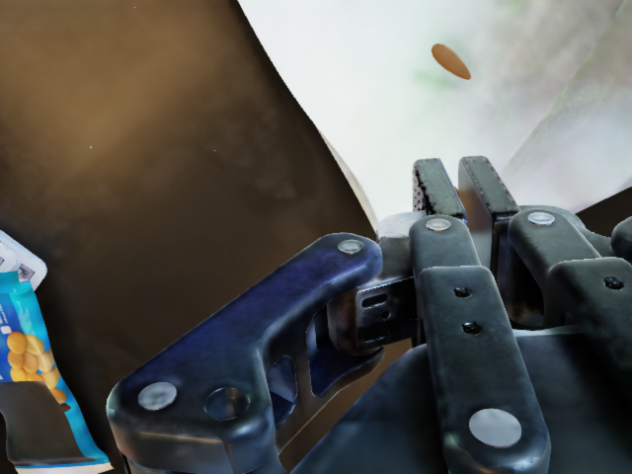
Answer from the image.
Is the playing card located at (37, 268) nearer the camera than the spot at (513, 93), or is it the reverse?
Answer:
the spot at (513, 93)
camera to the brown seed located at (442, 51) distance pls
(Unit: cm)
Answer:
approximately 21.7 centimeters
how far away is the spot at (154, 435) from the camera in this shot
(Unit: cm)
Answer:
approximately 8.2 centimeters
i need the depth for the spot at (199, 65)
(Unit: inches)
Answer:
approximately 9.4 inches
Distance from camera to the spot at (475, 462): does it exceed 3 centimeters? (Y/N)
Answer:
Y
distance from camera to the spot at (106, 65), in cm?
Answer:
approximately 23.9 centimeters
